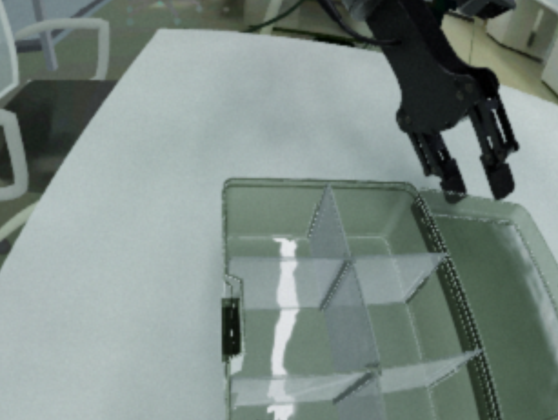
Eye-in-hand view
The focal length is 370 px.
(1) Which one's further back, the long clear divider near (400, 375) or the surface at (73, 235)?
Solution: the surface at (73, 235)
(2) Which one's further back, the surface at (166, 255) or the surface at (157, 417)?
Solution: the surface at (166, 255)
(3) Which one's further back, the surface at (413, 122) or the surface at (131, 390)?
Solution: the surface at (413, 122)
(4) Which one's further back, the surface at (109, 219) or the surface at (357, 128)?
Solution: the surface at (357, 128)
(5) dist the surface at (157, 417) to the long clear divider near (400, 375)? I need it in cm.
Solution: 11.0 cm
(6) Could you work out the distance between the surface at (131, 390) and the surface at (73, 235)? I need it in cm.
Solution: 10.7 cm
